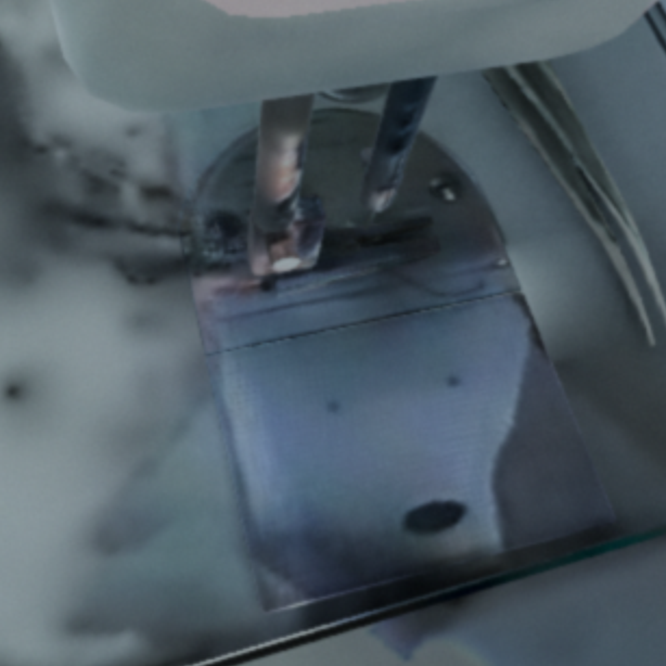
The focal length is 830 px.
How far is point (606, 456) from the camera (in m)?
0.151
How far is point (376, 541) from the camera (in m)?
0.141
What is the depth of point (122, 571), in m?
0.137
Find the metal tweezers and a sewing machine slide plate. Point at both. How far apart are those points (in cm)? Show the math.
Metal tweezers: pixel (526, 87), depth ≈ 17.5 cm
Sewing machine slide plate: pixel (465, 382), depth ≈ 15.5 cm
Offset in the image plane ≈ 6.1 cm
Depth offset = 17.5 − 15.5 = 2.0 cm
Distance = √(offset in the image plane² + depth offset²) = √(6.1² + 2.0²) = 6.4 cm
